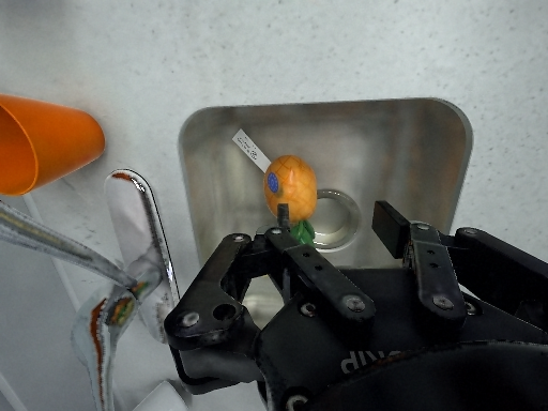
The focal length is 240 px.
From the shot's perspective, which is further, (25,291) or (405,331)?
(25,291)

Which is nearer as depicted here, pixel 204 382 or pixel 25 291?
pixel 204 382

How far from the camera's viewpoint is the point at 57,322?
1.087ft

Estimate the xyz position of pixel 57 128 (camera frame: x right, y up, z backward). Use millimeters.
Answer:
(-174, 62, -192)

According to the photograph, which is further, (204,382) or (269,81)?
(269,81)

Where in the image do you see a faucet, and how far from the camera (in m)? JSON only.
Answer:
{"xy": [99, 360], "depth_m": 0.184}

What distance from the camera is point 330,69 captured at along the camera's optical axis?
195mm

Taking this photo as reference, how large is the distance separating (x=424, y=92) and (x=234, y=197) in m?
0.300

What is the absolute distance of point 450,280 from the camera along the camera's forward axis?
78mm

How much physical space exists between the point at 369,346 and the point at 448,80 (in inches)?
8.35

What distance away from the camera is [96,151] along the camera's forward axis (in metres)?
0.239

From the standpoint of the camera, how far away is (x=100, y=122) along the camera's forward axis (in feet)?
0.797

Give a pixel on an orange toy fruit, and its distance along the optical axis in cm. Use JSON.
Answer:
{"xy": [283, 179], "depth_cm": 31.5}

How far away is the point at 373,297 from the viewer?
8.1 cm

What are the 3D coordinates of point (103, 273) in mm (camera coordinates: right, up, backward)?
(-135, -54, -189)

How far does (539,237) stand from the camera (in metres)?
0.220

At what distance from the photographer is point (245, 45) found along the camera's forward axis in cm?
19.8

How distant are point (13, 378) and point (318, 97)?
463 mm

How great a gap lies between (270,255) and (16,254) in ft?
1.144
